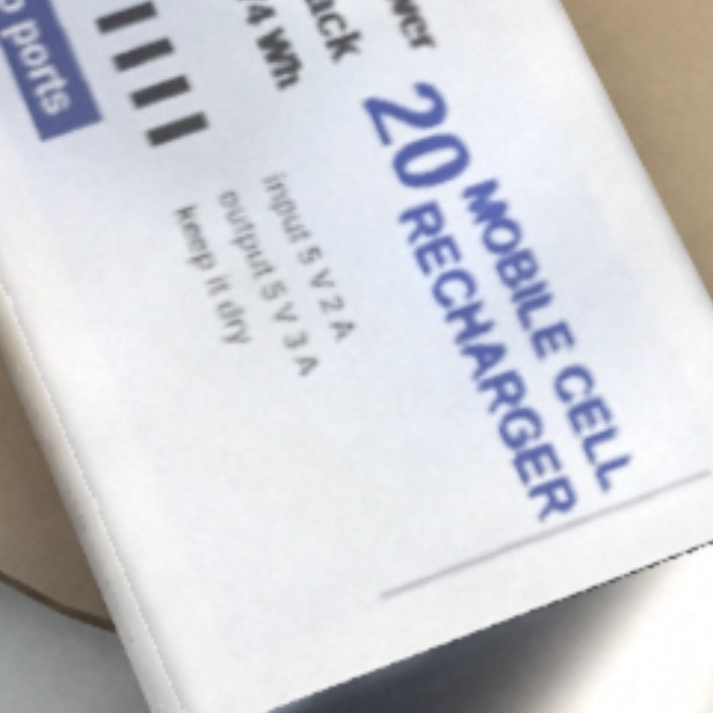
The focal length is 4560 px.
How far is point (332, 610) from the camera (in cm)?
45.4
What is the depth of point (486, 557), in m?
0.457
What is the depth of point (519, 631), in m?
0.452
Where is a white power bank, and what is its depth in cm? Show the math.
Location: (347, 581)
Opposite edges: (73, 529), (694, 269)
Apparent size = sqrt((694 - 73)**2 + (529 - 269)**2) = 673 px
Real size ~ 6.9 cm
Depth = focal length * real size / apparent size = 4560 * 6.9 / 673 = 46.8 cm
